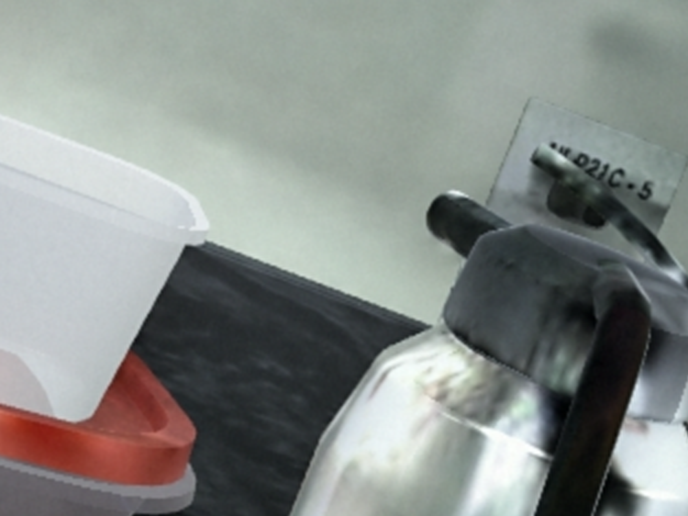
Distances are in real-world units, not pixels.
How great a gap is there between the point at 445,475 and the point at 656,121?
241 mm

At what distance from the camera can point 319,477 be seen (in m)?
0.541

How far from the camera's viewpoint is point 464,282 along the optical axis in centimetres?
54.1

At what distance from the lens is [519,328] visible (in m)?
0.516

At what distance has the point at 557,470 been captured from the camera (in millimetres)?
483

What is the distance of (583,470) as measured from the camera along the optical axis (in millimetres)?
480

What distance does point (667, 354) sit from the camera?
20.34 inches

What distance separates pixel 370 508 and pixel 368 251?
0.197 m

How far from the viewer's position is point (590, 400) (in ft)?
1.588

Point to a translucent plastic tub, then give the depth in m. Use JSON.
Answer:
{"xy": [42, 242], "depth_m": 0.525}

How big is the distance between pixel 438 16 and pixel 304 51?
0.180ft

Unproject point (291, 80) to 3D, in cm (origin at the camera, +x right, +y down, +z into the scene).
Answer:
(-2.1, -7.1, 68.3)

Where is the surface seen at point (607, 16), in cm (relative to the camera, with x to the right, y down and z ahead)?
(10.4, -9.6, 68.4)

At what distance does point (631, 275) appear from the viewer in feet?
1.716
